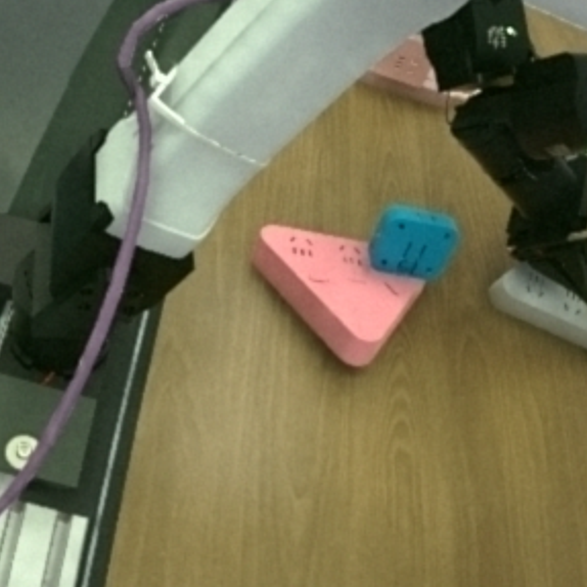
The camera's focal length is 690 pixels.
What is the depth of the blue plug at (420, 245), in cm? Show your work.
Physical span ≈ 6.7 cm
Endpoints: (372, 235), (451, 252)
Apparent span = √((451 − 372)² + (252 − 235)²) = 81 px
Depth = focal length × physical span / apparent span = 690 × 6.7 / 81 = 57.1 cm
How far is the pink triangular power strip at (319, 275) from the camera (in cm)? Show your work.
Physical span ≈ 13.0 cm
Endpoints: (259, 232), (394, 328)
Apparent span = √((394 − 259)² + (328 − 232)²) = 166 px
Depth = focal length × physical span / apparent span = 690 × 13.0 / 166 = 54.0 cm
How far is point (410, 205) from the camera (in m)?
0.67
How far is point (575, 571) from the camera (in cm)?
45.8
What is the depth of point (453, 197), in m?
0.69
